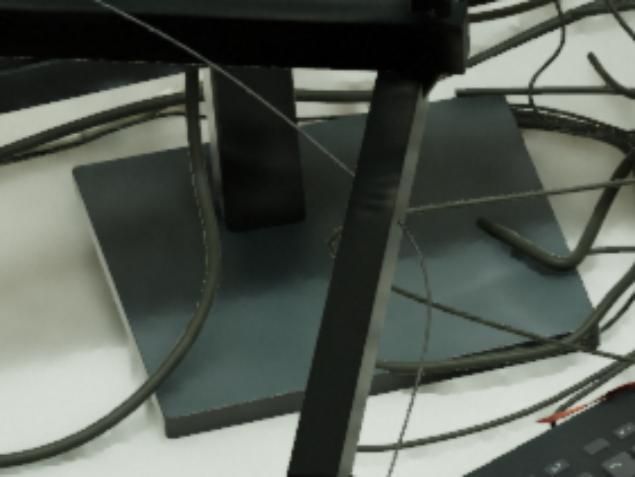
**Question:** Could you estimate how far pixel (x=188, y=218) is from the camera? Round it.
**Answer:** It's 8ft away.

**Question:** Could you estimate how far the cable at (x=202, y=310) is from the camera? Round it.
**Answer:** It's 8ft away.

**Question:** Could you estimate how far pixel (x=28, y=139) is from the camera? Round it.
**Answer:** It's 9ft away.

**Question:** Could you estimate how far pixel (x=389, y=148) is from the camera? Round it.
**Answer:** It's 6ft away.

**Question:** Could you estimate how far pixel (x=39, y=292) is from the camera? Round it.
**Answer:** It's 8ft away.

**Question:** Could you estimate how far pixel (x=120, y=344) is from the camera? Round it.
**Answer:** It's 8ft away.

